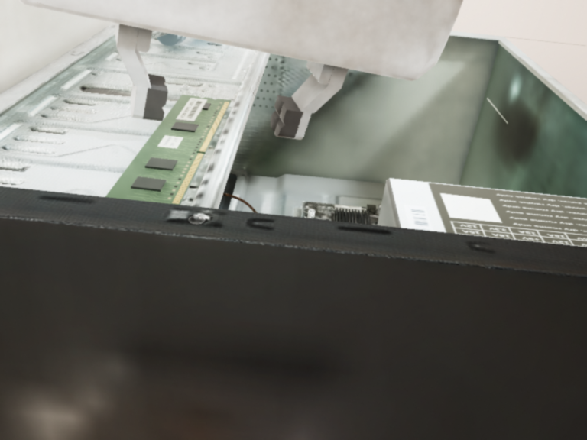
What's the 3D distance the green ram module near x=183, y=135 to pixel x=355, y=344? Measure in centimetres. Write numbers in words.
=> fourteen centimetres
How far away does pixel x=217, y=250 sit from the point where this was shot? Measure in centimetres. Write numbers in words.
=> nineteen centimetres
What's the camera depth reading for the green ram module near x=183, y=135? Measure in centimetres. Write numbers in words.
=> twenty-eight centimetres
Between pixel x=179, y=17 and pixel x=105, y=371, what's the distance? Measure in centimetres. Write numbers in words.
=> fifteen centimetres
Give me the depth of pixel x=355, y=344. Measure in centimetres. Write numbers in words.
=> twenty-one centimetres
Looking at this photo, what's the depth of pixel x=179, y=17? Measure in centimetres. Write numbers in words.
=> twenty-three centimetres
